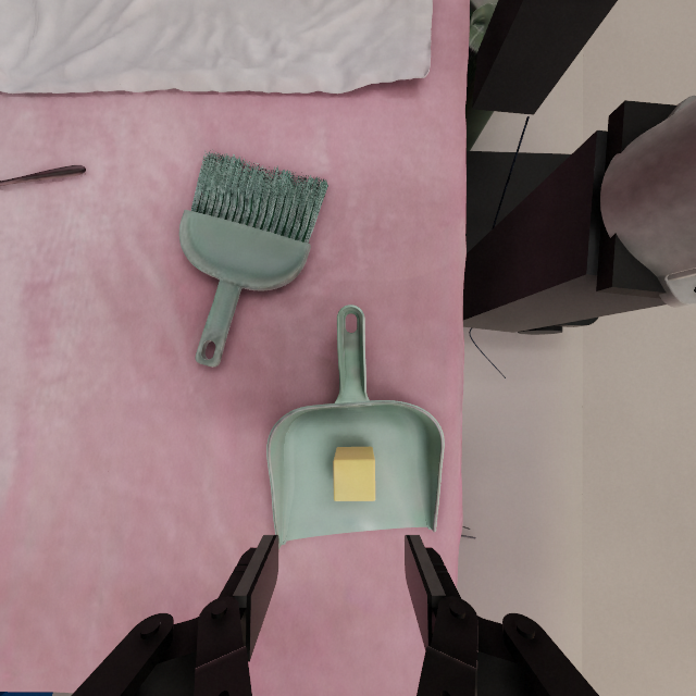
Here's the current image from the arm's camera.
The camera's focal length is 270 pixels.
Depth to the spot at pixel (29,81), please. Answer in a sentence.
It's roughly 0.259 m from the lens.
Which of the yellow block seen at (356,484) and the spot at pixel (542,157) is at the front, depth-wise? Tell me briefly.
Going with the yellow block seen at (356,484).
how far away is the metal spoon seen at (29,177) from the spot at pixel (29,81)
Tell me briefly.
Just about 0.097 m.
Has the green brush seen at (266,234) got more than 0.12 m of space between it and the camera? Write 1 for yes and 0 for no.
1
